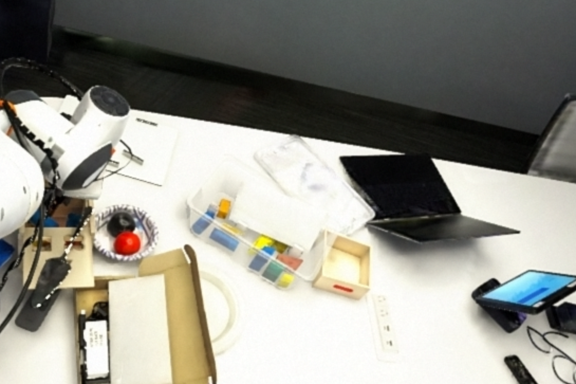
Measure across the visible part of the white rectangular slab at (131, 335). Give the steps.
Real size: about 11.5 cm
Edges: (109, 337), (167, 332)
Apparent size = sqrt((167 - 109)^2 + (337 - 332)^2) = 58 px
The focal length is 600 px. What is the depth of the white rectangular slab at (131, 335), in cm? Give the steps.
Distance = focal length * real size / apparent size = 600 * 11.5 / 58 = 119.0 cm
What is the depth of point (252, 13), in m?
2.712
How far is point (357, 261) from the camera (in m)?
1.550
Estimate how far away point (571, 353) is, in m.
1.617
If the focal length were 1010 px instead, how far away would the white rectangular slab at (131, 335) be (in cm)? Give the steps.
Distance = focal length * real size / apparent size = 1010 * 11.5 / 58 = 200.3 cm
